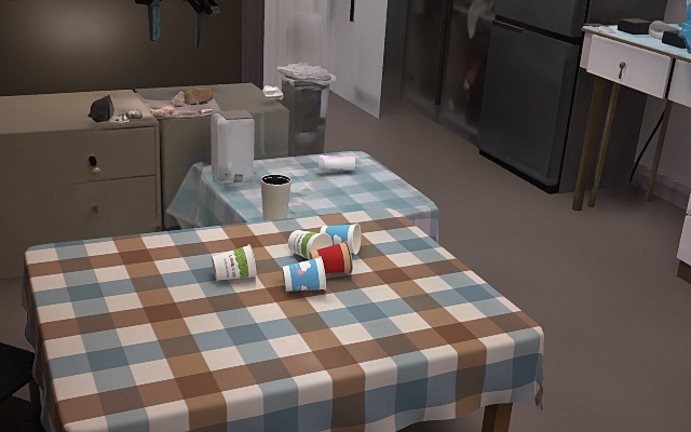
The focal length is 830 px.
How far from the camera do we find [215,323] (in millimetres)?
1587

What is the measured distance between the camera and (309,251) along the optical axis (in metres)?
1.817

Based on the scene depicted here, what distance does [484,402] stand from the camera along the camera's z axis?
161.2 cm

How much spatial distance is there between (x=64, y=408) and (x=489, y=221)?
7.261ft

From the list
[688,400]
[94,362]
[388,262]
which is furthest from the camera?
[688,400]

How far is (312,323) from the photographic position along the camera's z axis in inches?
63.29

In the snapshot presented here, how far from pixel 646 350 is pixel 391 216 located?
916mm

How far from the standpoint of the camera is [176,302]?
1.651 m

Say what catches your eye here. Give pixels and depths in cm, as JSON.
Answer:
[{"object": "blue white paper cup", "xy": [303, 278], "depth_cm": 169.4}, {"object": "white green paper cup", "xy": [242, 268], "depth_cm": 172.8}, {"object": "white rounded box", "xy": [236, 143], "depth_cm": 245.5}, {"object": "beige tumbler", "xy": [272, 207], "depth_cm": 218.3}]

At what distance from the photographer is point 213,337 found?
1.540 meters

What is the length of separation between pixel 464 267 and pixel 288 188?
55.2 cm

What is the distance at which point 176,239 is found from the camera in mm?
1924

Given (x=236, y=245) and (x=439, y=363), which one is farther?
(x=236, y=245)

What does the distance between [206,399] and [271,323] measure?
0.267m

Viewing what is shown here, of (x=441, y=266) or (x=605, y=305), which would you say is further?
(x=605, y=305)

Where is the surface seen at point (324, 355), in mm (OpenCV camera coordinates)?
(-38, 253, 1504)

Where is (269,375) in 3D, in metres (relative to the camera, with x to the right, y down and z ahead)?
(-0.132, 0.276, 1.438)

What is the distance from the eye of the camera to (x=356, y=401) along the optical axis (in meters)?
1.472
